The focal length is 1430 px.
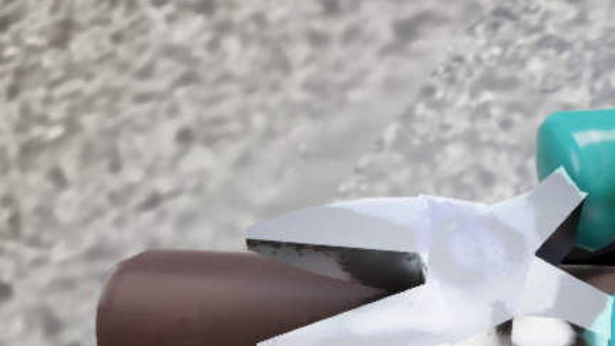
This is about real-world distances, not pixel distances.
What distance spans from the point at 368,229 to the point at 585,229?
32 mm

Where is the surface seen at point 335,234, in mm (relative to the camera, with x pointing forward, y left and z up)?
(198, -4, -8)

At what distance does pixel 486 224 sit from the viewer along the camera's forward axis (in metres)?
0.20

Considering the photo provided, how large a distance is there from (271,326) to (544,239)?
0.04 m

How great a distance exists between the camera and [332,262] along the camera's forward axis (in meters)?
0.20

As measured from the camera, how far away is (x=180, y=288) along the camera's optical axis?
8.73 inches

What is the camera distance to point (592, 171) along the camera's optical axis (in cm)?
19.9

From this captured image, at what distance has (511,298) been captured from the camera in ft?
0.62

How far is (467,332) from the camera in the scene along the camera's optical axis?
185 mm

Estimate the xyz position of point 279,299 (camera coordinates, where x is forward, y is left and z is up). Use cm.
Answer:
(21.5, 0.4, -1.9)

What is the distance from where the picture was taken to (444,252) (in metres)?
0.19

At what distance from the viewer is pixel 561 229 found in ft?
0.65

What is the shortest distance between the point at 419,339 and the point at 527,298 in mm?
16
